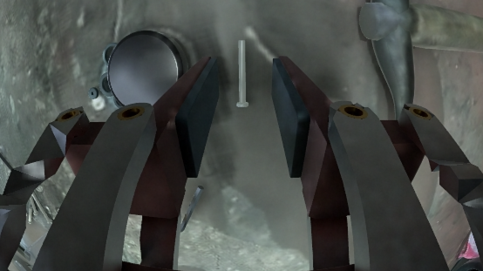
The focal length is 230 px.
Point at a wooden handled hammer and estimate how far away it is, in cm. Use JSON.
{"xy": [382, 21], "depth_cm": 9.5}
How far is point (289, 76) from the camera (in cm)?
7.8
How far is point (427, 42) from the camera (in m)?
0.10
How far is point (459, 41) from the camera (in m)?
0.10
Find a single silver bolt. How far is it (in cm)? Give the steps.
Location: (242, 56)
Endpoints: (242, 40), (242, 106)
Apparent size = 106 - 40 = 66 px
True size ~ 3.7 cm
Distance from the camera = focal length * true size / apparent size = 230 * 3.7 / 66 = 12.9 cm
